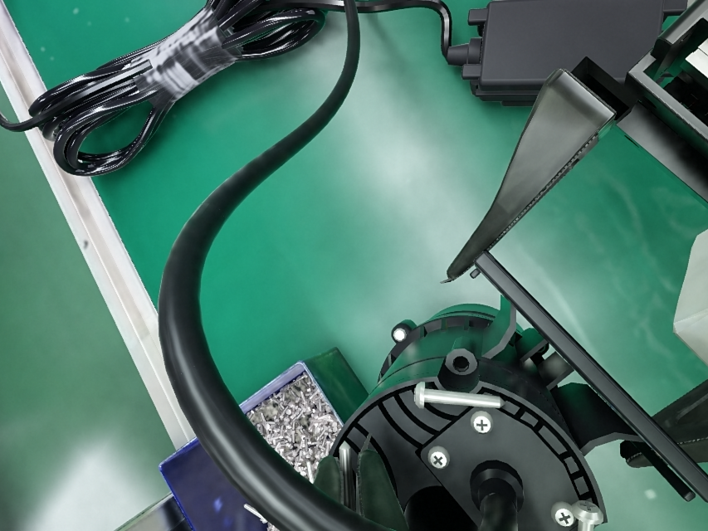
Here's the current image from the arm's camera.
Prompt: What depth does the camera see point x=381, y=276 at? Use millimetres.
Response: ~295 millimeters

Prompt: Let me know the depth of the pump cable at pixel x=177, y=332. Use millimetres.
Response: ~62 millimeters

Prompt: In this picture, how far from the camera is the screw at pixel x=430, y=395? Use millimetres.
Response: ~101 millimeters

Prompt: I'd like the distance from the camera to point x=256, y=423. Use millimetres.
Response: ~313 millimeters

